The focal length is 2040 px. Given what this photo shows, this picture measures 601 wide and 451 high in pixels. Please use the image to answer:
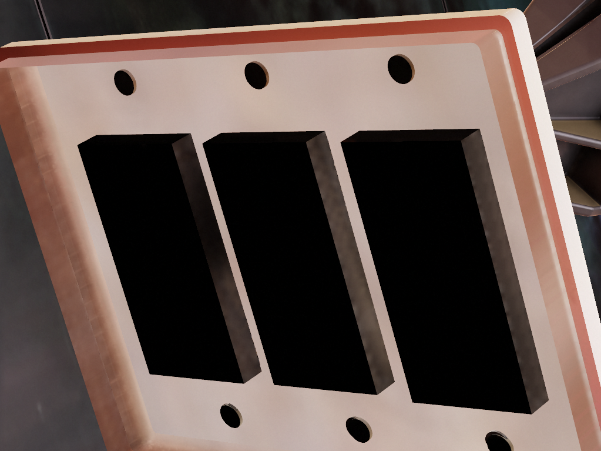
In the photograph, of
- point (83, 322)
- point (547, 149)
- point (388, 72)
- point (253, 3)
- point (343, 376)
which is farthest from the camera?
point (253, 3)

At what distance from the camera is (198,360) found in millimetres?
538

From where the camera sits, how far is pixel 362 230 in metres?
0.490

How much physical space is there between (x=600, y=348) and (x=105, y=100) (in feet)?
0.507

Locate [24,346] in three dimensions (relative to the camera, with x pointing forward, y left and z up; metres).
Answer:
(0.709, 0.096, -0.042)

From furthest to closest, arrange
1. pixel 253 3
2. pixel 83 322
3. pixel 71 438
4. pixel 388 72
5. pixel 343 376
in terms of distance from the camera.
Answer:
pixel 253 3, pixel 71 438, pixel 83 322, pixel 343 376, pixel 388 72

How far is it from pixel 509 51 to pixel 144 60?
0.395 feet

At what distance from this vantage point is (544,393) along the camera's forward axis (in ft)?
1.543

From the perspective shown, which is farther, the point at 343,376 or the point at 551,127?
the point at 343,376

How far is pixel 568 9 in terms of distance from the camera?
60.2 cm

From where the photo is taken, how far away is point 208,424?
1.836ft

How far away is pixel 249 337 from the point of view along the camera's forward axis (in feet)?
1.742

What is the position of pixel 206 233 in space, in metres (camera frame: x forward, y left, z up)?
(0.519, 0.024, -0.002)

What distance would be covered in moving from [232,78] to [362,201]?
49 mm

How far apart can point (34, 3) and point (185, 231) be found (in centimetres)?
21.4

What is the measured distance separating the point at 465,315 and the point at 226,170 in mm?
73

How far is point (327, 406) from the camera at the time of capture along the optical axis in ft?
1.720

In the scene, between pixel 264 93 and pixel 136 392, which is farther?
pixel 136 392

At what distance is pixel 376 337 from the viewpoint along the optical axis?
49.8cm

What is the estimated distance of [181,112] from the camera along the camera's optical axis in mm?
514

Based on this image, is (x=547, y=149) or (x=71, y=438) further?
(x=71, y=438)

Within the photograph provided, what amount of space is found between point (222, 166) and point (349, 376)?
60 mm

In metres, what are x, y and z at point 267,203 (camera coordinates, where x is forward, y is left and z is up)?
(0.496, 0.008, 0.005)
